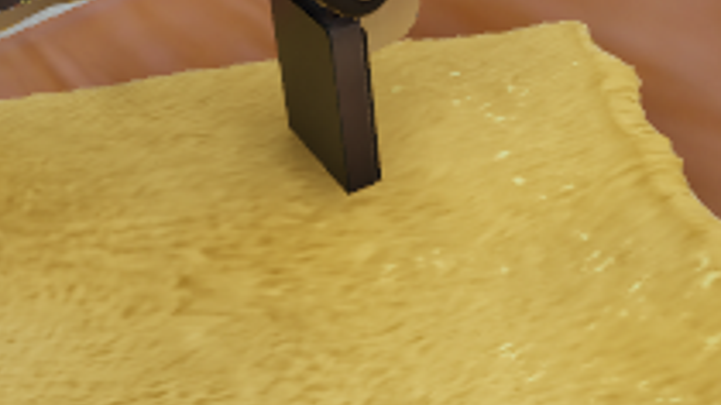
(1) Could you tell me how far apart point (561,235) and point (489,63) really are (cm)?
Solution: 5.4
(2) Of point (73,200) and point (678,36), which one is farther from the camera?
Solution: point (678,36)
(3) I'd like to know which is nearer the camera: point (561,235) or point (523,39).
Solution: point (561,235)
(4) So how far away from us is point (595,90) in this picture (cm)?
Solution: 26.6
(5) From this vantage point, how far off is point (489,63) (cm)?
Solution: 28.3
